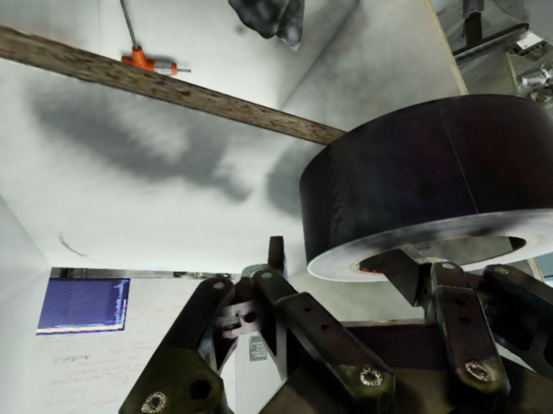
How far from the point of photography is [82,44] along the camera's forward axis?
30.3 centimetres

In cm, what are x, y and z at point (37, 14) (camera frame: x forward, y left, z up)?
(17.7, 14.1, 11.5)

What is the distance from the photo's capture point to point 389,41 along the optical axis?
0.319 metres

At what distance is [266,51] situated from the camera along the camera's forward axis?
435mm

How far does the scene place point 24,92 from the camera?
99 millimetres

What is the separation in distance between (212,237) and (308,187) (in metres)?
0.131

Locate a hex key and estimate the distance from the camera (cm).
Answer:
[151, 65], 42.7 cm

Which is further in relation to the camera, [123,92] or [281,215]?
[281,215]

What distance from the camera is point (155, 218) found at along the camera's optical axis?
20.8 cm

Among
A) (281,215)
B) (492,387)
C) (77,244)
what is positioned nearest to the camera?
(492,387)

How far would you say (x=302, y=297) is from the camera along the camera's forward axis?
98 millimetres

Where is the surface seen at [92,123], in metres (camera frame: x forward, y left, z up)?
(0.115, 0.071, 0.032)

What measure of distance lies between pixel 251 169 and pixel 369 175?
0.062m

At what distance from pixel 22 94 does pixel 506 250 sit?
21.8 cm

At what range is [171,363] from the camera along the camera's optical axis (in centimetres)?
7.9

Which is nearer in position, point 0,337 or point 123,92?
point 123,92

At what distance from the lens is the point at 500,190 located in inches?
3.85

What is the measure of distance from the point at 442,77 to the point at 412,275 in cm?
20.5
